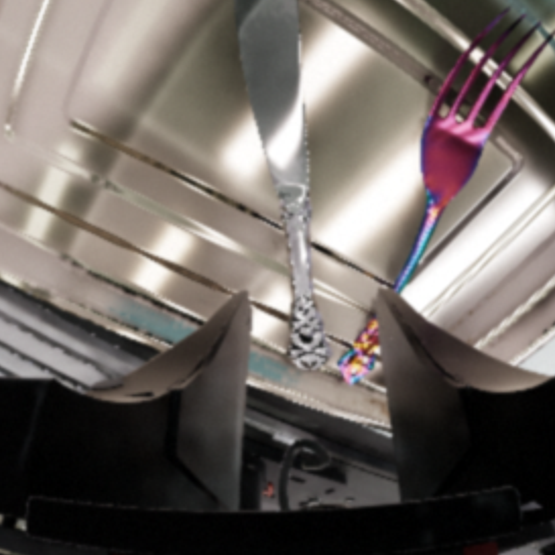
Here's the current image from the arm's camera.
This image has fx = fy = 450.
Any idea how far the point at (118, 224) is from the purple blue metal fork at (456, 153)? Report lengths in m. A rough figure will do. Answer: The Euclidean distance from the point at (118, 224) to the purple blue metal fork at (456, 153) measures 0.15 m.
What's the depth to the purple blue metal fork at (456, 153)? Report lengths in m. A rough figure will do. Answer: The picture puts the purple blue metal fork at (456, 153) at a depth of 0.16 m.
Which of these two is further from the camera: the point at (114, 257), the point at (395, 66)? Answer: Of the point at (114, 257) and the point at (395, 66), the one sitting further away is the point at (114, 257).
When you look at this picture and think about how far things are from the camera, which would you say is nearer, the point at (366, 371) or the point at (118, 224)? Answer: Checking the point at (366, 371) against the point at (118, 224), the one with less depth is the point at (118, 224).
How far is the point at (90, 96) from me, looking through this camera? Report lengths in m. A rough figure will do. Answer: Looking through the camera, the point at (90, 96) is about 0.15 m away.
